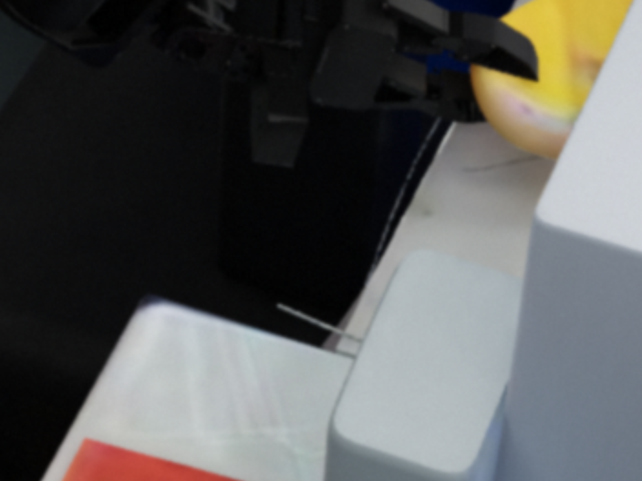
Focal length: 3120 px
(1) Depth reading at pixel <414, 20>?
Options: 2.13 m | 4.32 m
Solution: 2.13 m
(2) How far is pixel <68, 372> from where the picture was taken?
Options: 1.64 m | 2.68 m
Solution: 2.68 m
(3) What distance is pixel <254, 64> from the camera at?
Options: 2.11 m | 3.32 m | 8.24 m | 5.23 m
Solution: 2.11 m
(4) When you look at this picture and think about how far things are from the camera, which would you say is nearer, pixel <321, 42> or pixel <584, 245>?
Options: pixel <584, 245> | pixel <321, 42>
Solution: pixel <584, 245>
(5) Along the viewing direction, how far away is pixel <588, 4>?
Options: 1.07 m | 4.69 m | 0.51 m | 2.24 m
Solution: 2.24 m
